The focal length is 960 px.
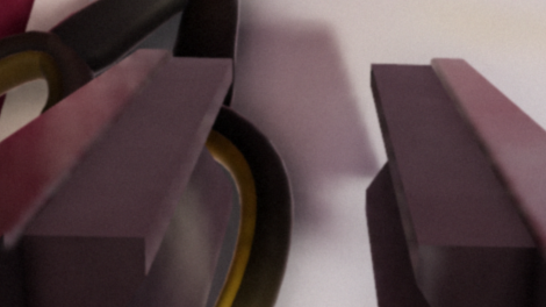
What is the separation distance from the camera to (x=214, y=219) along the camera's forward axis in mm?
108

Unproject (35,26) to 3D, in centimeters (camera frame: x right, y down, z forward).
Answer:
(-3.8, -2.1, 15.7)

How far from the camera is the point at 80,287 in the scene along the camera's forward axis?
0.062m

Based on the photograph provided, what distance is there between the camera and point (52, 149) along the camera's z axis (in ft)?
0.250

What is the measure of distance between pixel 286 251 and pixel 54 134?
0.054 metres

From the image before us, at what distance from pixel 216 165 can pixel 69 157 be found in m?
0.048

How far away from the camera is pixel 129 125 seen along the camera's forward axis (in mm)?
87

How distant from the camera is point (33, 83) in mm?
153

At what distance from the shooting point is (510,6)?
153 mm

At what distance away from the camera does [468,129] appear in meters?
0.087

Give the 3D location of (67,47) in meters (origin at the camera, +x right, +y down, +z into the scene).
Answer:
(-0.030, -0.016, 0.143)

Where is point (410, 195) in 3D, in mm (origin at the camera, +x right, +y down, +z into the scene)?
(10, 3, 69)

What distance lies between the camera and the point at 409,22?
0.152m

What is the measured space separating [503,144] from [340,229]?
0.199ft

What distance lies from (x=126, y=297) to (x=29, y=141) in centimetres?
2.2

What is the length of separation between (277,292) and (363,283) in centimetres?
1.4

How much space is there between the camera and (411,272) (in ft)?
0.286

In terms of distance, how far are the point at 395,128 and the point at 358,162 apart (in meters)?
0.055
